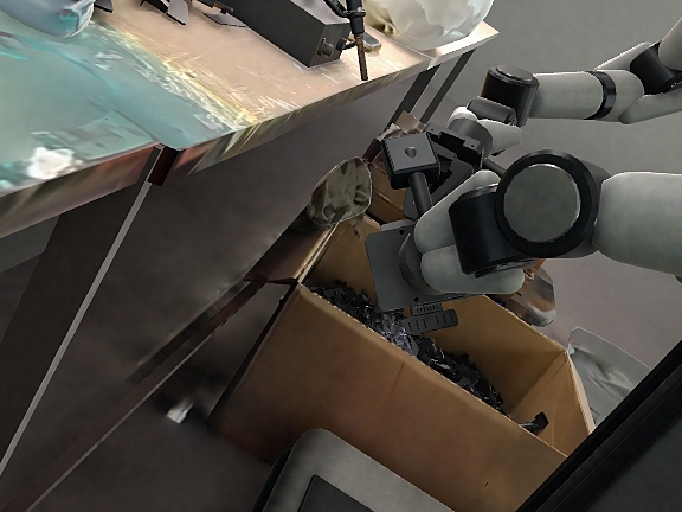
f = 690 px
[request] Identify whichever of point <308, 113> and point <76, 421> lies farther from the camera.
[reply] point <76, 421>
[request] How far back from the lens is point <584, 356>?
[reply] approx. 237.8cm
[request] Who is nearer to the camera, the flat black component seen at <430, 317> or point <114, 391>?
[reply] the flat black component seen at <430, 317>
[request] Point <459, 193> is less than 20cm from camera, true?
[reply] nope
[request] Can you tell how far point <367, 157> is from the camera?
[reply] approx. 157.1cm
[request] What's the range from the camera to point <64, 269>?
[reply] approx. 41.6cm
